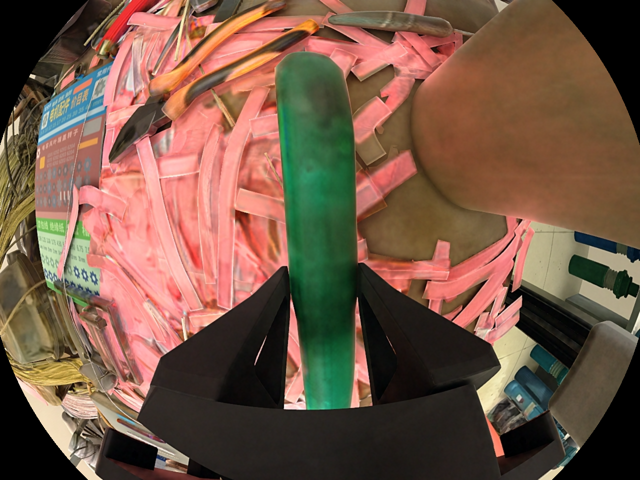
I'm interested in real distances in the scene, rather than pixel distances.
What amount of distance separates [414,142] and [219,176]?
0.142 meters

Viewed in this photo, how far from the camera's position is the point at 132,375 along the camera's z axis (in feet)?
0.589

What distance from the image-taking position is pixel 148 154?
0.440 feet

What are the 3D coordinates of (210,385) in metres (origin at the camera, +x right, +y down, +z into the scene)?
(-0.021, 0.028, 0.035)

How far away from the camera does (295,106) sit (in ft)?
0.264

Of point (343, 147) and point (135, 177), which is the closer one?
point (343, 147)

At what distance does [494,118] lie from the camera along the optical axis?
64mm

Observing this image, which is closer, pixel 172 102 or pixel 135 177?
pixel 172 102

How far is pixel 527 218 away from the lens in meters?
0.089

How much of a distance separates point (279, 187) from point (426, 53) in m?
0.160

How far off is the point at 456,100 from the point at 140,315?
30.0cm

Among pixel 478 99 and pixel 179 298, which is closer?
pixel 478 99

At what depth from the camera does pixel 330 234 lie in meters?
0.095

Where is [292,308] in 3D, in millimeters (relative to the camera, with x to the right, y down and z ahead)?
(-21, 51, 166)

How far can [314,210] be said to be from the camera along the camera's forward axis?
92 mm

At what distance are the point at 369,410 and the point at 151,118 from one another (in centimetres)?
20.5

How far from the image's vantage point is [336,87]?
0.276 feet
